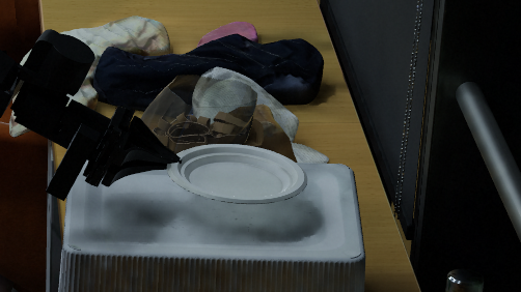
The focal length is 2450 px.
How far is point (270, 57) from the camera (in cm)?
371.1
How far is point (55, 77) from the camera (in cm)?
290.2
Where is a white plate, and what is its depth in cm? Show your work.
Location: (273, 178)
Edges: (168, 173), (306, 173)
Apparent size = 306 - 168 = 138 px
True size ≈ 17.2 cm
Distance = focal length · true size / apparent size = 2450 · 17.2 / 138 = 305.4 cm
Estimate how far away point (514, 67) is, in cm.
334.0
